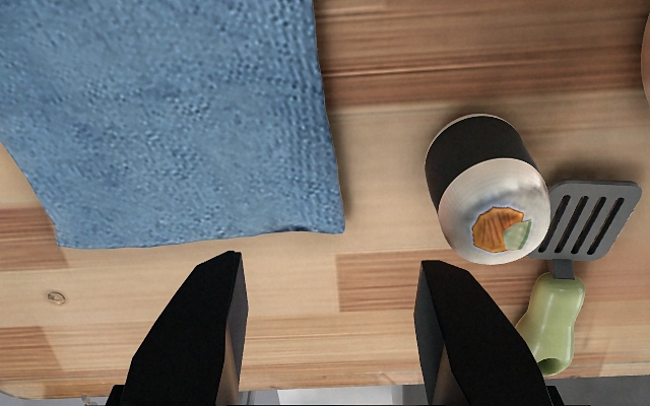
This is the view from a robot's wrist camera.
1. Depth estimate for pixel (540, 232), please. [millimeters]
Approximately 137 millimeters
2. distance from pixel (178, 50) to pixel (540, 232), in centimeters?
Approximately 11.6 centimeters
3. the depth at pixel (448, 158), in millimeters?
Approximately 147 millimeters
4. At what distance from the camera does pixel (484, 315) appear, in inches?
Approximately 4.1 inches
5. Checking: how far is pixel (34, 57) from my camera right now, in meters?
Approximately 0.145 meters
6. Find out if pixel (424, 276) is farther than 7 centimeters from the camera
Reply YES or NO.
YES
